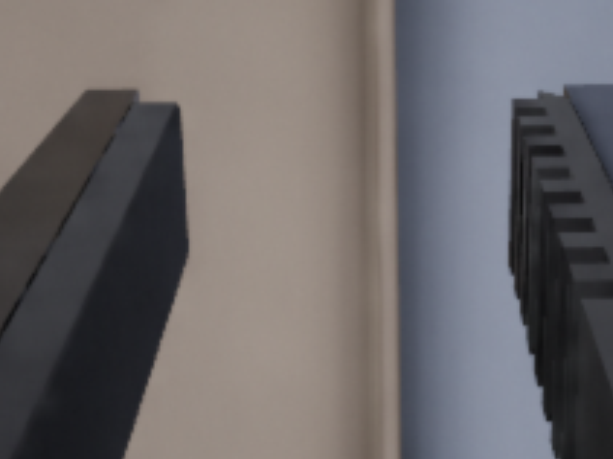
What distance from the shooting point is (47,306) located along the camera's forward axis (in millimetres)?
64

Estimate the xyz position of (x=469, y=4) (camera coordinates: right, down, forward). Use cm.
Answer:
(2.0, -2.7, 16.7)

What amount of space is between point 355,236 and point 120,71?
0.037 metres

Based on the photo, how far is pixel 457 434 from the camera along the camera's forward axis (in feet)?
0.542

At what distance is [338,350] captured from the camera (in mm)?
167

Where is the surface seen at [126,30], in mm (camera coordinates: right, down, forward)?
(-23, -25, 176)

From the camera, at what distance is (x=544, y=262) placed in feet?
0.251

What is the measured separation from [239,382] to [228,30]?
0.142ft

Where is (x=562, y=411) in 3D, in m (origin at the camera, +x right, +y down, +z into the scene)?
(0.013, 0.009, 0.071)

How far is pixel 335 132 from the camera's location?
0.168 meters

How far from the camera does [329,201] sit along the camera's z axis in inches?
6.61

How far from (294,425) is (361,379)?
0.034ft

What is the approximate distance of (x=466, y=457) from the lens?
0.165m

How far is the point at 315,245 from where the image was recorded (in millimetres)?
168

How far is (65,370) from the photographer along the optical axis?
0.059 metres
